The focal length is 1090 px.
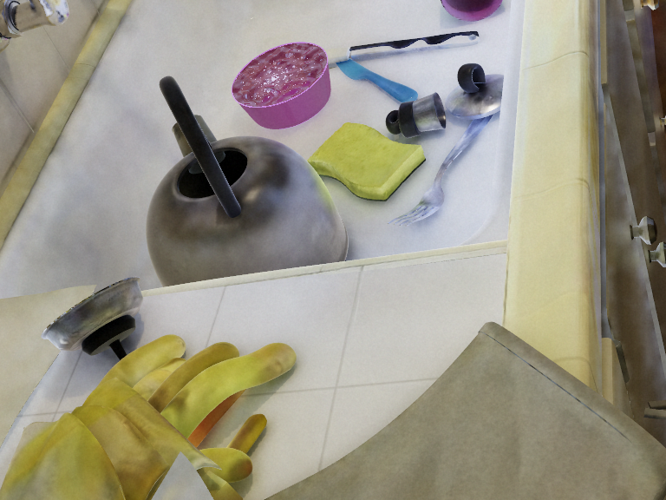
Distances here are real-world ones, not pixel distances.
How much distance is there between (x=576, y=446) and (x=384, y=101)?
744 millimetres

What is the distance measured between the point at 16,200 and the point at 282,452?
1.593 ft

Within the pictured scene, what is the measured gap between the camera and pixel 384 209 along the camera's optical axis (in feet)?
3.67

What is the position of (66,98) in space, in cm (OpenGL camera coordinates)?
(-28.4, 16.1, -116.0)

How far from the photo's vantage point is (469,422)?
2.007 feet

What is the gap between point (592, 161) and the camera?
805mm

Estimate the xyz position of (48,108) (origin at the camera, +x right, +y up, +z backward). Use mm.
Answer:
(-300, 149, -1147)

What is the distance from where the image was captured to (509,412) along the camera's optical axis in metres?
0.60

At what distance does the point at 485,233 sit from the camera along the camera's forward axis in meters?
0.80

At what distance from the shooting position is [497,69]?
4.012 feet

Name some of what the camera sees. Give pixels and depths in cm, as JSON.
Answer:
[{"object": "small metal cup", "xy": [421, 117], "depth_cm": 116.2}, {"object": "steel fork", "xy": [435, 192], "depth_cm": 110.1}, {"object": "blue utensil", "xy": [353, 72], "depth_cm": 131.5}, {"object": "purple bowl", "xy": [280, 86], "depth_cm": 126.4}, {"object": "metal strainer", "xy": [111, 315], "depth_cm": 77.5}, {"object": "yellow sponge", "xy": [366, 160], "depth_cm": 115.0}]

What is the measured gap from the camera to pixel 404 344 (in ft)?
2.36

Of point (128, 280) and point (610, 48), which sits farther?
point (610, 48)

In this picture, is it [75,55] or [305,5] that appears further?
[305,5]

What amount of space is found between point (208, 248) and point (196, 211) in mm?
37

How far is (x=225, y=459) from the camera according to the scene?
669mm

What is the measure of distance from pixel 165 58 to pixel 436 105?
0.35m

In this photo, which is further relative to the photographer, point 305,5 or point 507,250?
point 305,5
